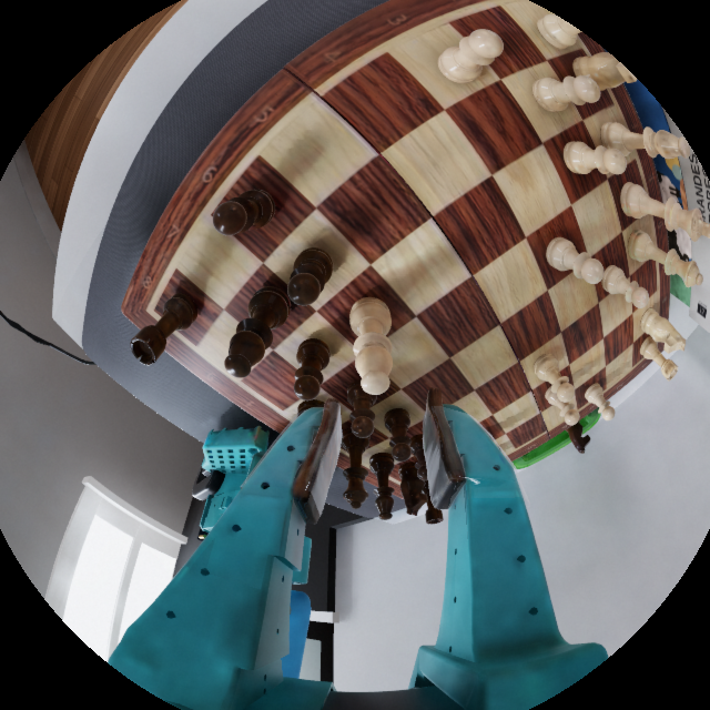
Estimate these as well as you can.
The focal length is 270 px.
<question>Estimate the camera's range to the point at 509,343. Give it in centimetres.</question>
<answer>Approx. 12.3 centimetres.</answer>
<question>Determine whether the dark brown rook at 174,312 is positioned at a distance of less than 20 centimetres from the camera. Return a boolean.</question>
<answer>True</answer>
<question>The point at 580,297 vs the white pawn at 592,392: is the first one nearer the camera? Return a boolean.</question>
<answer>True</answer>
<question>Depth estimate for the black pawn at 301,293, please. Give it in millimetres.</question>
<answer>Approx. 77 millimetres.</answer>
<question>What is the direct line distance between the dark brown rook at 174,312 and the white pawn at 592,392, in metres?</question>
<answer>Approx. 0.253 metres.</answer>
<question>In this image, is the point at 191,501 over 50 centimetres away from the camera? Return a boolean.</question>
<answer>True</answer>
